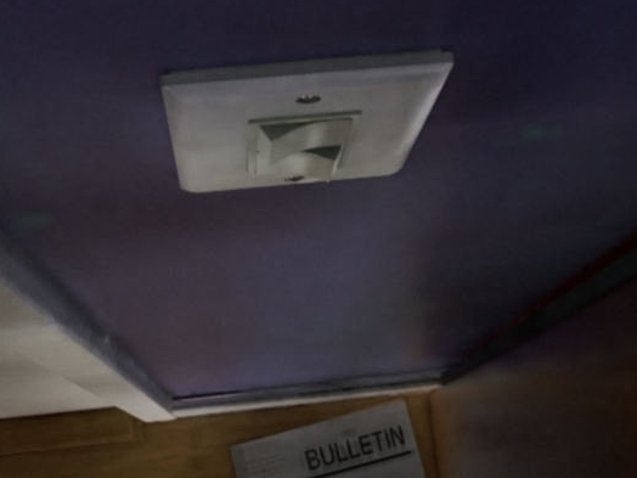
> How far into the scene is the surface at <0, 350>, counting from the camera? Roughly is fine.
93 cm.
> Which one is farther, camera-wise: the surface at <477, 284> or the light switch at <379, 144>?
The surface at <477, 284>.
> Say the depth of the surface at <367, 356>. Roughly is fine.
130 cm.
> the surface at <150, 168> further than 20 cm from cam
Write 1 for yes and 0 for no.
1
